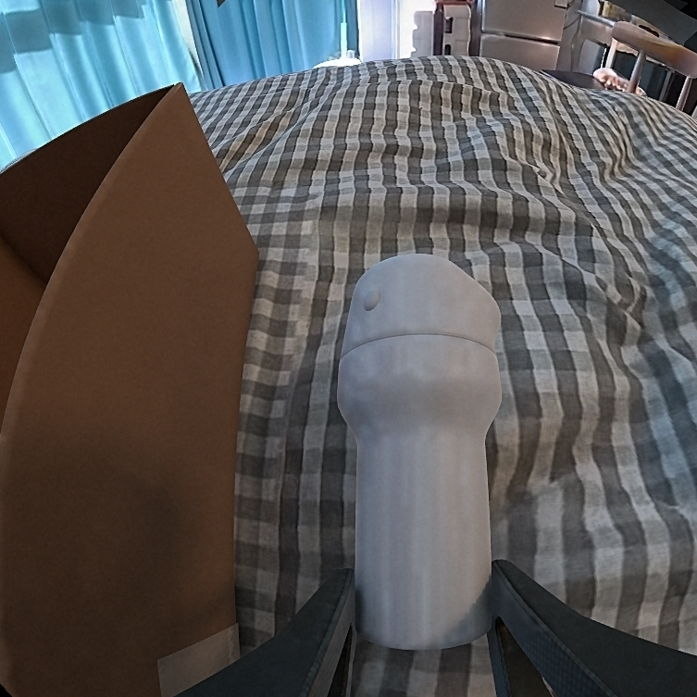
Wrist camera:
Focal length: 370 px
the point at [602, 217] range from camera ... 19.1 cm
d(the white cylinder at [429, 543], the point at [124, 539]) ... 7.5 cm
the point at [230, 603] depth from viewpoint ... 11.6 cm
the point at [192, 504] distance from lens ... 10.8 cm
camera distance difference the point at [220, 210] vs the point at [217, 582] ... 3.8 cm
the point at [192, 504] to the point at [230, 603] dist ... 4.9 cm
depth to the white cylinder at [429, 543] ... 6.7 cm
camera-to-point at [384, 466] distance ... 7.9 cm
